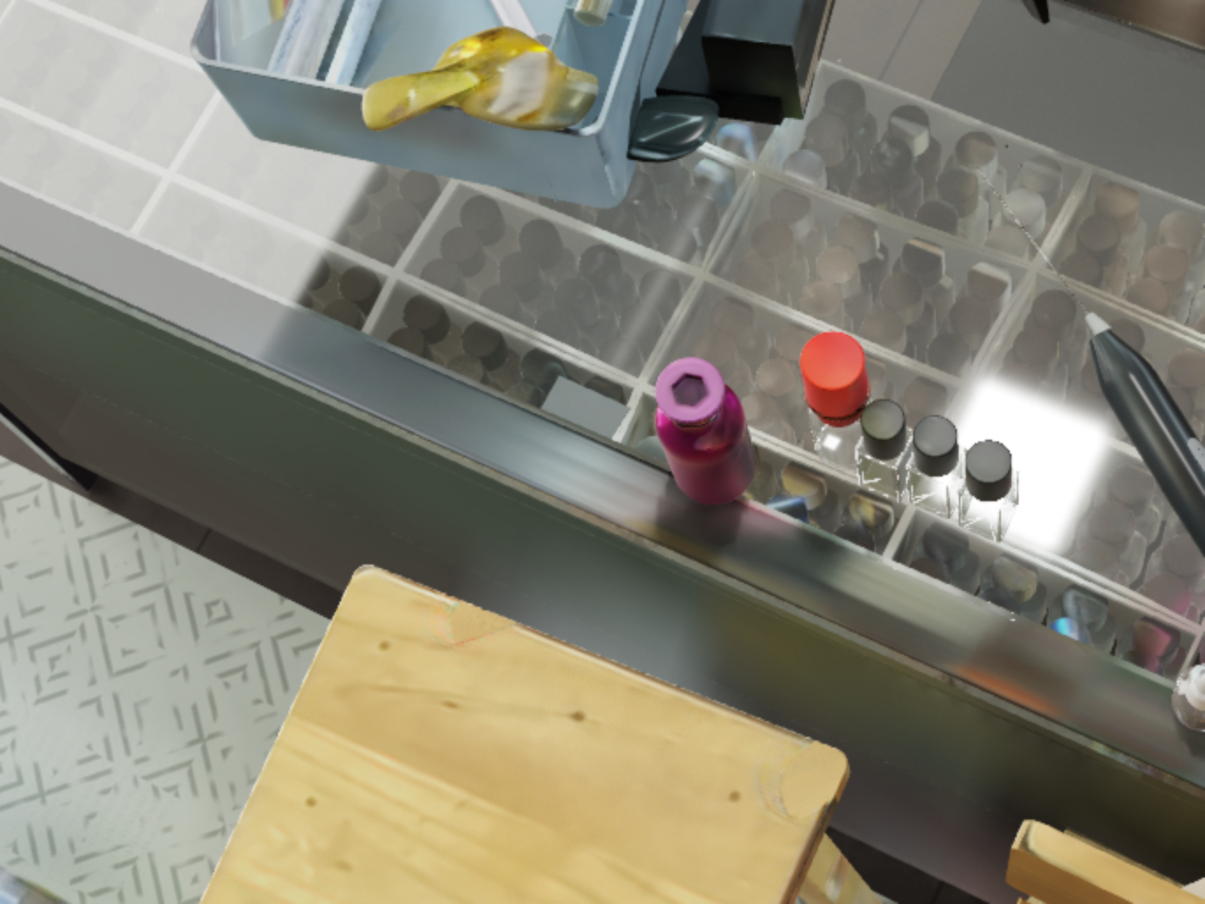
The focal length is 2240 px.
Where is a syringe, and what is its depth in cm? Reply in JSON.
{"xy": [514, 7], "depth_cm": 134.9}
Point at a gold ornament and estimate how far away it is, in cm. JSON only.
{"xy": [511, 81], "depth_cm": 122.2}
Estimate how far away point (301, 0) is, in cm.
136.4
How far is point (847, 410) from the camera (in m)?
1.142
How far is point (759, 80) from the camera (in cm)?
127.6
